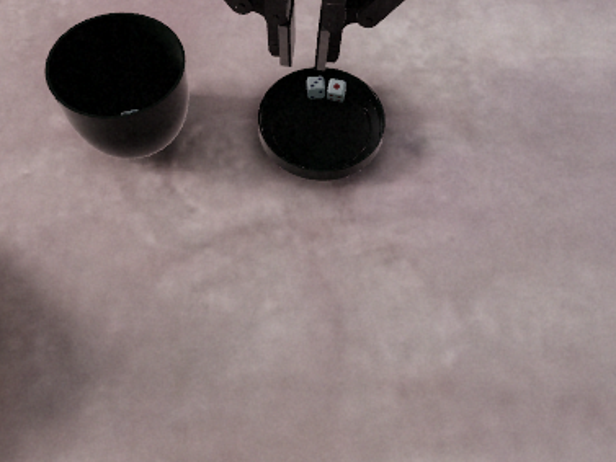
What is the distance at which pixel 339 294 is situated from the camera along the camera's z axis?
1.343ft

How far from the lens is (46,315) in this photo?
0.40 metres

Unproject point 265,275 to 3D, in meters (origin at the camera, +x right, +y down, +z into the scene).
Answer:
(-0.024, 0.025, 0.414)

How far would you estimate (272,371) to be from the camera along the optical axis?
0.39 m

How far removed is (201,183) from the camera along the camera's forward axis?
17.28 inches

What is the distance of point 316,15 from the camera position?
50.3cm

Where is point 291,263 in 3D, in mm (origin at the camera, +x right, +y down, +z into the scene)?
(-9, 19, 417)

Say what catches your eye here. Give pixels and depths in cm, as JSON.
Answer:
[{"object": "black container", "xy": [293, 129], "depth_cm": 45.4}]

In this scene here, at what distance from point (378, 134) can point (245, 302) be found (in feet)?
0.46

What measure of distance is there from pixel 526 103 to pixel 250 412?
0.28 meters

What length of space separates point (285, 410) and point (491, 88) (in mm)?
259

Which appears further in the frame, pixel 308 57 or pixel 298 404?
pixel 308 57

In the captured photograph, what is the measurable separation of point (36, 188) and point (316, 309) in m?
0.19

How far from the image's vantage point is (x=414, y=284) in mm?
413

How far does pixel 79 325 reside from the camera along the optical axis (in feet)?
1.31

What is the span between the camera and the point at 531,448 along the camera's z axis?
0.37 m
